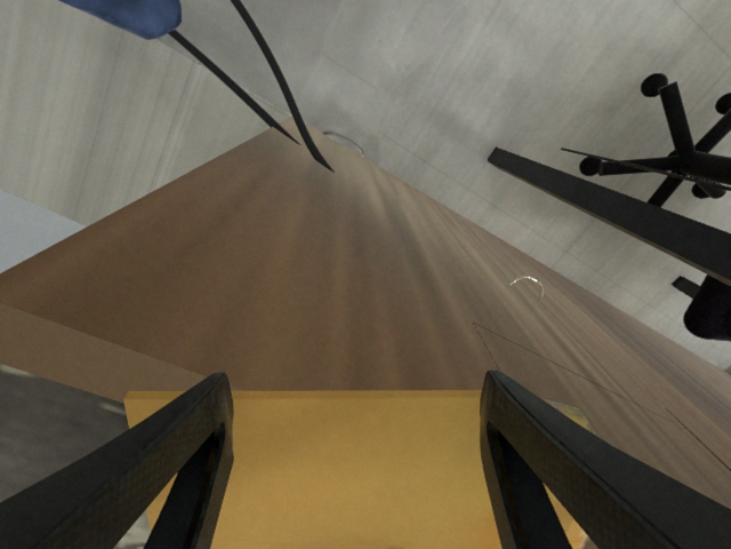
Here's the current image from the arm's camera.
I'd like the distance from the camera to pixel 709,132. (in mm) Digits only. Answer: 906
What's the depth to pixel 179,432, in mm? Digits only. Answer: 67
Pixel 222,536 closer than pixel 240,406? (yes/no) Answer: No.
